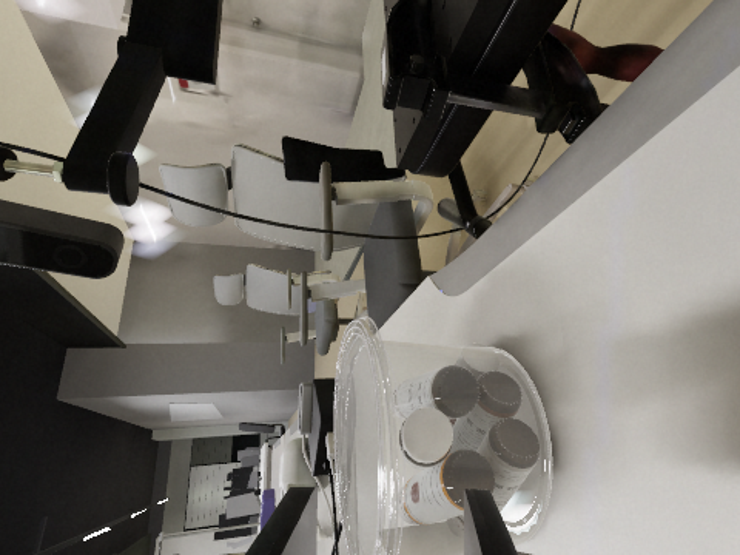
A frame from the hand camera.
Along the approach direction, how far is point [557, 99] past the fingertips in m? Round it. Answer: 0.12 m
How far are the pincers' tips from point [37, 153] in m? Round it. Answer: 0.36 m
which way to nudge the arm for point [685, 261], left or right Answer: right
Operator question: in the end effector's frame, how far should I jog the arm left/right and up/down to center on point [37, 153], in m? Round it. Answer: 0.26 m left, 0.17 m up
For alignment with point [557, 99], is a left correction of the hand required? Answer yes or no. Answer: no
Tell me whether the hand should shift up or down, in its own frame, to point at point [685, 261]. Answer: up
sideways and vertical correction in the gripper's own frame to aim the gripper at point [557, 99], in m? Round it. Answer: 0.09 m right, 0.18 m up
